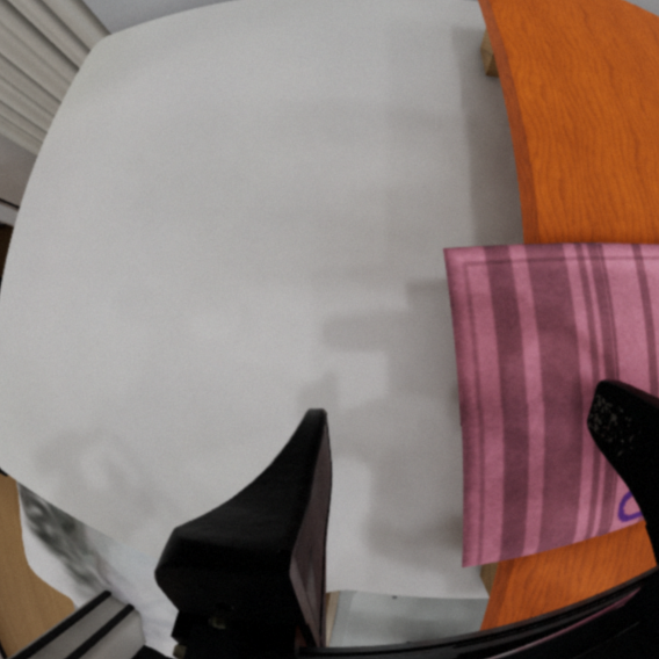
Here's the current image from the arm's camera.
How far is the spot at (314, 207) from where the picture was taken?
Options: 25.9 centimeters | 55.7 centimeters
25.9 centimeters
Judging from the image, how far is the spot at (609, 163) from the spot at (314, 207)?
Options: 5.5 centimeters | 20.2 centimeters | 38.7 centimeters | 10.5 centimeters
20.2 centimeters
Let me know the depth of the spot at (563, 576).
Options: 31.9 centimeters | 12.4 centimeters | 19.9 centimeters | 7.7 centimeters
12.4 centimeters
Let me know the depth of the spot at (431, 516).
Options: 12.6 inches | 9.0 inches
9.0 inches
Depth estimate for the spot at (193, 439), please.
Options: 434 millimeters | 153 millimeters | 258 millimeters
258 millimeters
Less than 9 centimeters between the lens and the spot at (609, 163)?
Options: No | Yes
No
